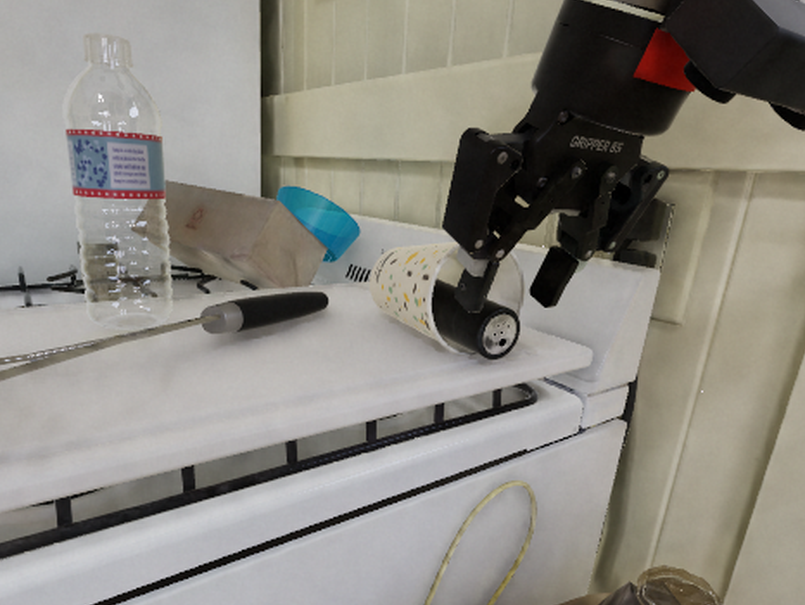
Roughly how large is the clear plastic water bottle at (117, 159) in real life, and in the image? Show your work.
True size ≈ 17.9 cm
Edges: (105, 60), (138, 328)
Size in pixels = sqrt((138 - 105)^2 + (328 - 60)^2) = 270 px
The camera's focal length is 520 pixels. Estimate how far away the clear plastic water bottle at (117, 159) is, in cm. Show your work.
Distance = focal length * true size / size in pixels = 520 * 17.9 / 270 = 34.5 cm
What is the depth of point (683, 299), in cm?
43.5
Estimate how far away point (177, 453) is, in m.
0.24
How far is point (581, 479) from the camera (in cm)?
44.0
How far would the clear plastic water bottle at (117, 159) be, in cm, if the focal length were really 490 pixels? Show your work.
Distance = focal length * true size / size in pixels = 490 * 17.9 / 270 = 32.5 cm
